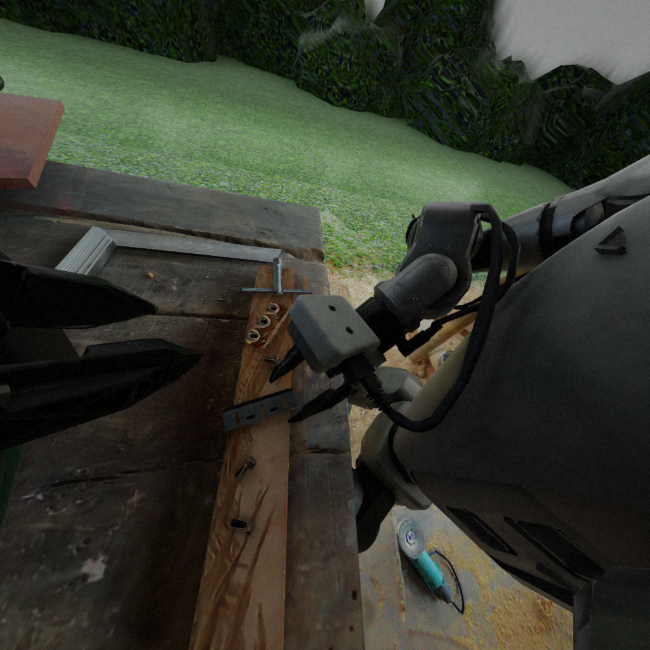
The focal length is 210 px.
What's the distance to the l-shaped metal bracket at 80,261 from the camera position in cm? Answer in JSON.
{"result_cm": 30}

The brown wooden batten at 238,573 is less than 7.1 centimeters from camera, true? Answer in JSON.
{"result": false}

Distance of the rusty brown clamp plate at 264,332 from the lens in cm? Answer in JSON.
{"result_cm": 28}

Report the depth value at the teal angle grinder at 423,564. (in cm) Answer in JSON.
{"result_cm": 74}

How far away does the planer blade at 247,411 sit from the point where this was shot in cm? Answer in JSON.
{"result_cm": 22}

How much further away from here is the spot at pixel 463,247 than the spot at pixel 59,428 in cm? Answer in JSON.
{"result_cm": 10}

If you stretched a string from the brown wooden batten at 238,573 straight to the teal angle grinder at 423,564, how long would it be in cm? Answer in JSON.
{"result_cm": 97}

